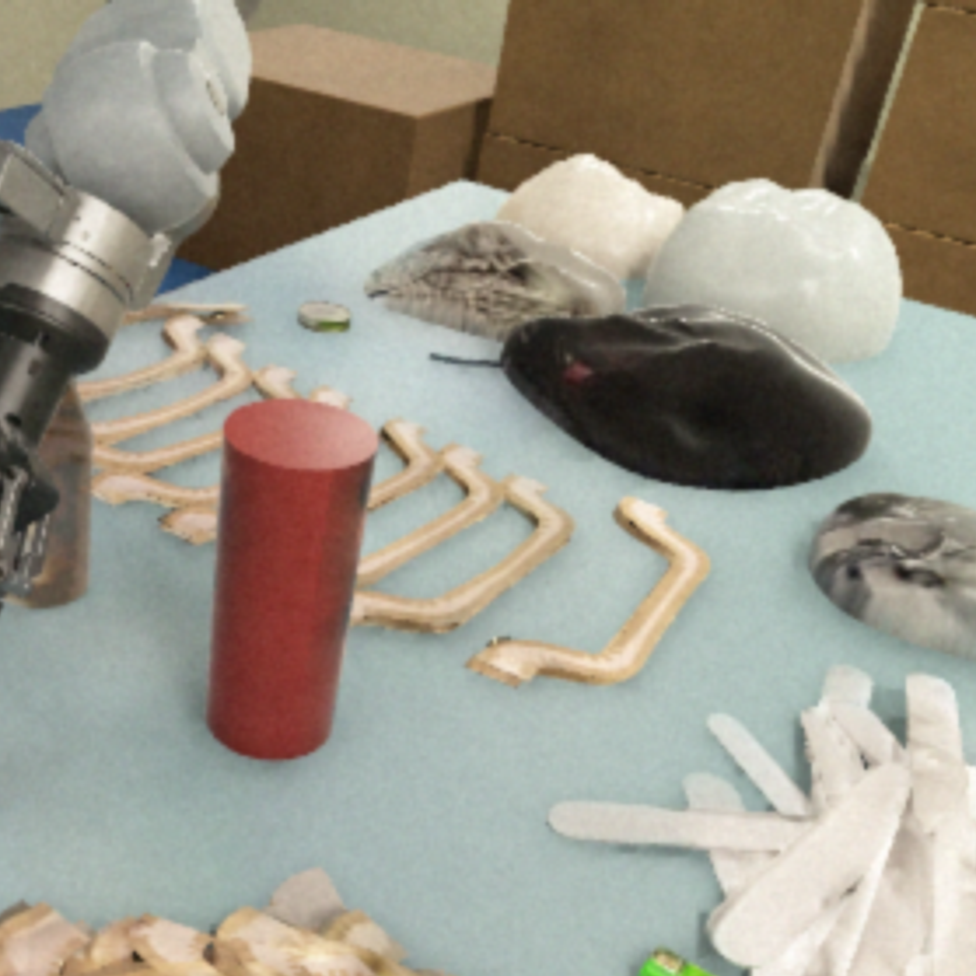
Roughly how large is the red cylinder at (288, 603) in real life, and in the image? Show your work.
Real size ≈ 19.5 cm
Edges: (278, 758), (302, 398)
Apparent size = sqrt((302 - 278)^2 + (758 - 398)^2) = 361 px
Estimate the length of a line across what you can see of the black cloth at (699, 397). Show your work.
Real size ≈ 32.7 cm
Edges: (503, 348), (870, 440)
Apparent size = sqrt((870 - 503)^2 + (440 - 348)^2) = 378 px
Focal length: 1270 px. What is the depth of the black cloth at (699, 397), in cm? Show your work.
Depth = focal length * real size / apparent size = 1270 * 32.7 / 378 = 109.9 cm
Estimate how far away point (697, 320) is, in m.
1.19
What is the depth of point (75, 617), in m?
0.79
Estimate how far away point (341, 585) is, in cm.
65.0
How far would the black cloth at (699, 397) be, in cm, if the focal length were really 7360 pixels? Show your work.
Depth = focal length * real size / apparent size = 7360 * 32.7 / 378 = 636.7 cm
